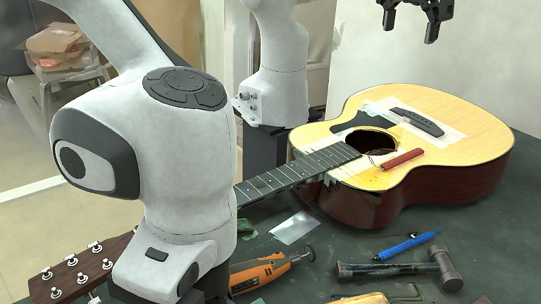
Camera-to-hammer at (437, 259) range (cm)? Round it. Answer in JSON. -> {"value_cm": 83}
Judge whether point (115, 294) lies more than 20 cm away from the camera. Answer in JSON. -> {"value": true}
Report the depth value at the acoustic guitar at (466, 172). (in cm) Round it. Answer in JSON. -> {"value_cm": 92}
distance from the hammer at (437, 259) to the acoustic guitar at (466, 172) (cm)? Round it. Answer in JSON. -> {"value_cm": 19}
